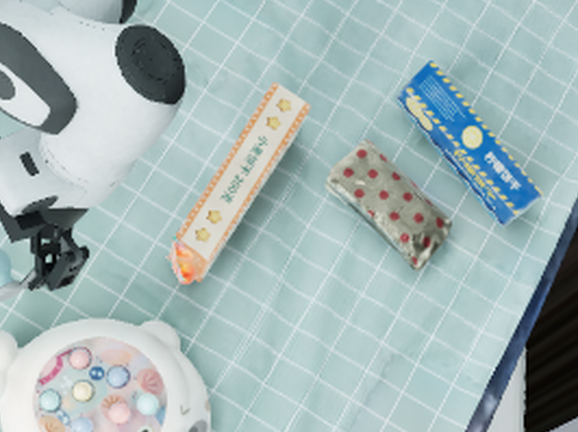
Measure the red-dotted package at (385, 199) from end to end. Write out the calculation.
True size ≈ 15.4 cm
Opposite edges: (341, 158), (438, 248)
Size in the image = sqrt((438 - 341)^2 + (248 - 158)^2) = 132 px
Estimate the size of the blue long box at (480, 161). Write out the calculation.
True size ≈ 20.6 cm
Opposite edges: (412, 78), (522, 212)
Size in the image = sqrt((522 - 412)^2 + (212 - 78)^2) = 173 px
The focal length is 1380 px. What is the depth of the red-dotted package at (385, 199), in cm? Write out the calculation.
Distance from the camera = focal length * true size / size in the image = 1380 * 15.4 / 132 = 161.0 cm
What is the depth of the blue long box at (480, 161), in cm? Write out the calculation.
Distance from the camera = focal length * true size / size in the image = 1380 * 20.6 / 173 = 164.3 cm
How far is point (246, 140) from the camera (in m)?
1.529
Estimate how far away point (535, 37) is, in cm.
173.6
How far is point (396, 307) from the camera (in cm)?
160.3
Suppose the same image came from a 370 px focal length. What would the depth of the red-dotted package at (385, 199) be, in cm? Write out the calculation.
Distance from the camera = focal length * true size / size in the image = 370 * 15.4 / 132 = 43.2 cm
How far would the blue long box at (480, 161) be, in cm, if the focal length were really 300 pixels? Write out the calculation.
Distance from the camera = focal length * true size / size in the image = 300 * 20.6 / 173 = 35.7 cm
